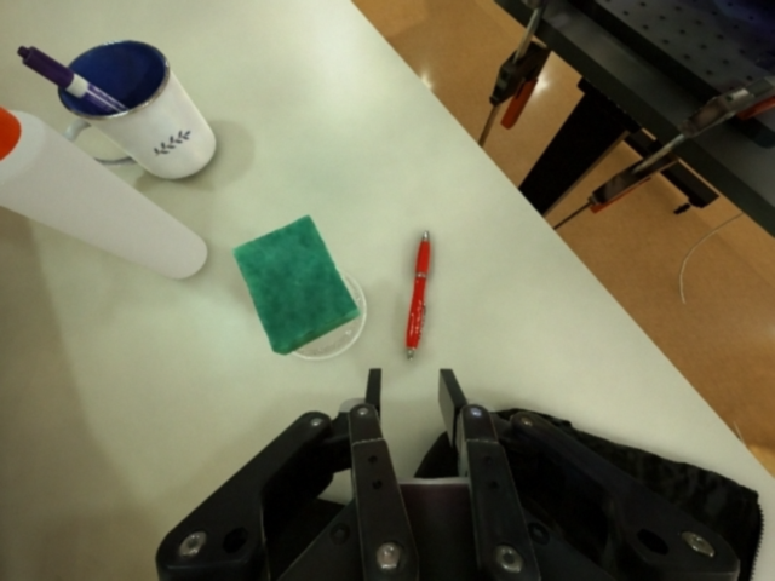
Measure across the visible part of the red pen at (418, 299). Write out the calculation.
True size ≈ 13.5 cm
Edges: (411, 359), (428, 231)
Size in pixels = sqrt((428 - 411)^2 + (359 - 231)^2) = 129 px
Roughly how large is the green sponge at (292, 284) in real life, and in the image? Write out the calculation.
True size ≈ 8.2 cm
Edges: (267, 233), (319, 337)
Size in pixels = sqrt((319 - 267)^2 + (337 - 233)^2) = 116 px
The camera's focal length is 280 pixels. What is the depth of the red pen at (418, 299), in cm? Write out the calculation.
Distance = focal length * true size / size in pixels = 280 * 13.5 / 129 = 29.3 cm
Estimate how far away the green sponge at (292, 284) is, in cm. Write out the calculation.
Distance = focal length * true size / size in pixels = 280 * 8.2 / 116 = 19.8 cm
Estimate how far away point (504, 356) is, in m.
0.270
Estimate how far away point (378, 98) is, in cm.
36.3
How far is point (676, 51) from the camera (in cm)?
26.8
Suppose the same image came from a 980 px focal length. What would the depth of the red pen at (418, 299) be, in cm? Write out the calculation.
Distance = focal length * true size / size in pixels = 980 * 13.5 / 129 = 102.6 cm
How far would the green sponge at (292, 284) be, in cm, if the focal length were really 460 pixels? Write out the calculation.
Distance = focal length * true size / size in pixels = 460 * 8.2 / 116 = 32.5 cm
